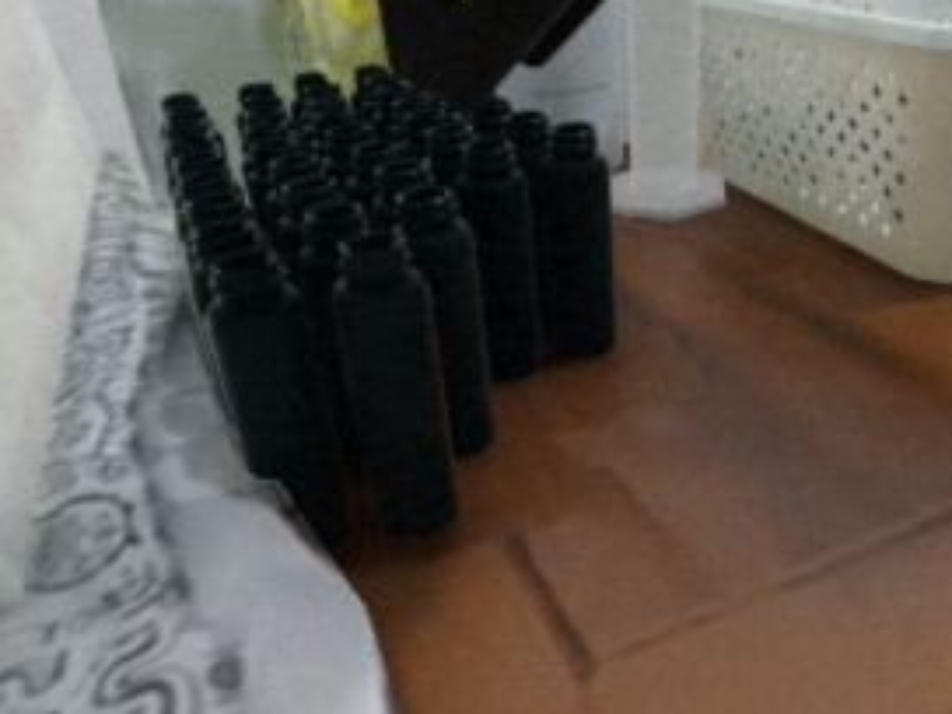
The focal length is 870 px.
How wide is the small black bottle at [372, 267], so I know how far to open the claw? About 18mm
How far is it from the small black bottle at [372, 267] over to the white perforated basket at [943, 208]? About 183mm
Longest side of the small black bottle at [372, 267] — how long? About 64mm
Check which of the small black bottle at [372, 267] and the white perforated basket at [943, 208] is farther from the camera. The white perforated basket
